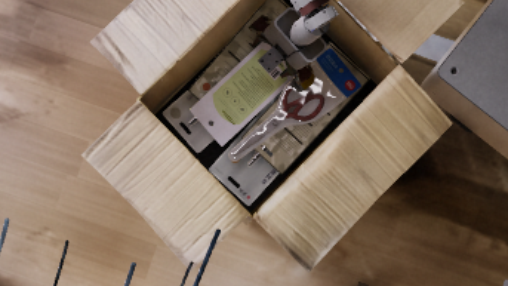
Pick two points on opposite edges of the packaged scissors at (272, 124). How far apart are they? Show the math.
Actual size ≈ 24.7 cm
Edges: (229, 159), (346, 66)
Size in the image = √((346 - 229)² + (159 - 66)²) = 149 px
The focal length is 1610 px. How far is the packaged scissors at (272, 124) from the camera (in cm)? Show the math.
Depth = focal length · actual size / size in the image = 1610 · 24.7 / 149 = 266.9 cm
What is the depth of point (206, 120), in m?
2.633
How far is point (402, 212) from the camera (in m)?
2.746
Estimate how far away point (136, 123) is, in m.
2.366
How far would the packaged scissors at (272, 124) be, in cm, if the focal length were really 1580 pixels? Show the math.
Depth = focal length · actual size / size in the image = 1580 · 24.7 / 149 = 261.9 cm
